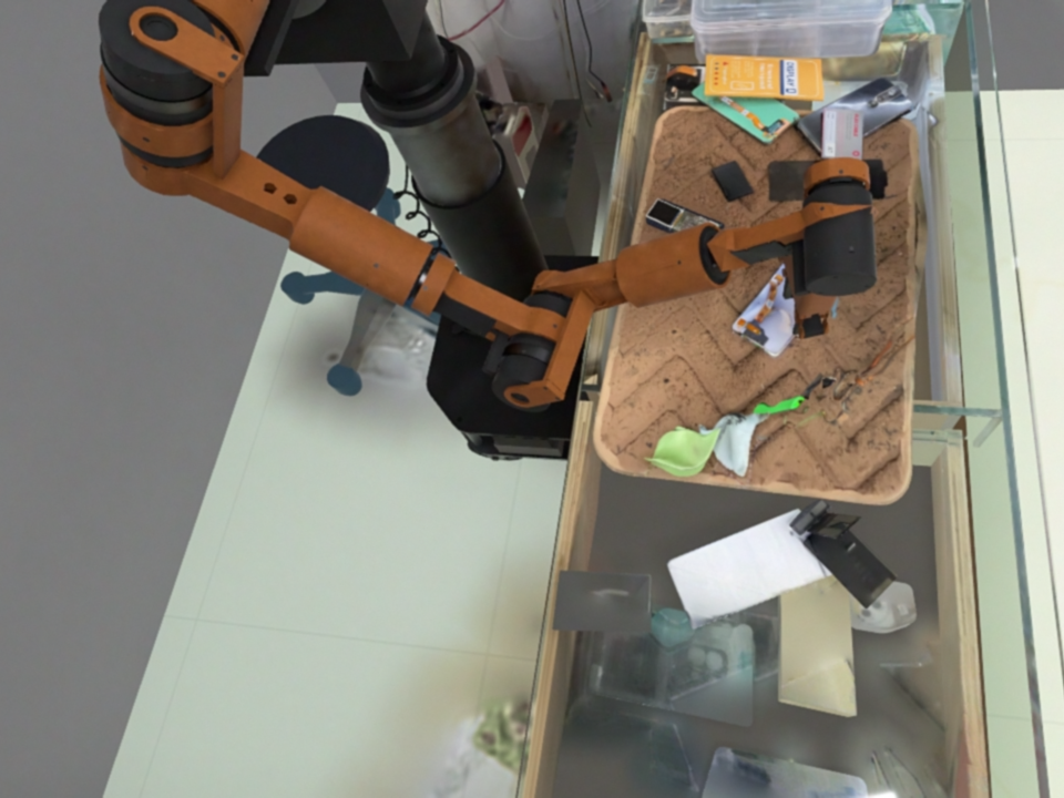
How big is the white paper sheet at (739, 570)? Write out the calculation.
Physical size ≈ 16.3 cm
Opposite edges: (679, 595), (804, 545)
Apparent size = √((804 − 679)² + (595 − 545)²) = 135 px
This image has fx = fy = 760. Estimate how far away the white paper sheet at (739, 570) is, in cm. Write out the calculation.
Depth = focal length × physical size ÷ apparent size = 760 × 16.3 ÷ 135 = 91.8 cm
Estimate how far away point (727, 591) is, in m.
0.918
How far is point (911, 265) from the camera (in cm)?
105.4
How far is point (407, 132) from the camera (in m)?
1.037
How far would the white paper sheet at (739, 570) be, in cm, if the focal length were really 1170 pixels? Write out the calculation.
Depth = focal length × physical size ÷ apparent size = 1170 × 16.3 ÷ 135 = 141.3 cm
